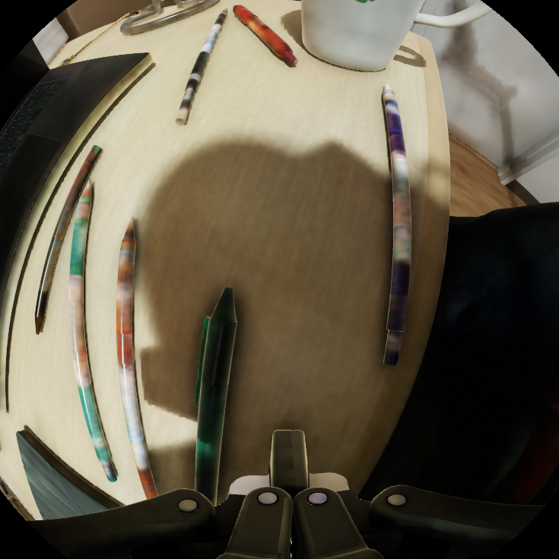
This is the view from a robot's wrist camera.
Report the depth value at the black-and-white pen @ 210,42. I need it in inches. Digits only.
4.6
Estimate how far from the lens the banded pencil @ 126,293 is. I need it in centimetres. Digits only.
9.7
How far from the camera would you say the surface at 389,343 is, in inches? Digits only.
3.7
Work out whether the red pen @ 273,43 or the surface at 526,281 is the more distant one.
red pen @ 273,43
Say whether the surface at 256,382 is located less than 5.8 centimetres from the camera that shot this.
no
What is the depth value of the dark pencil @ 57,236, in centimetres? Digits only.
10.1
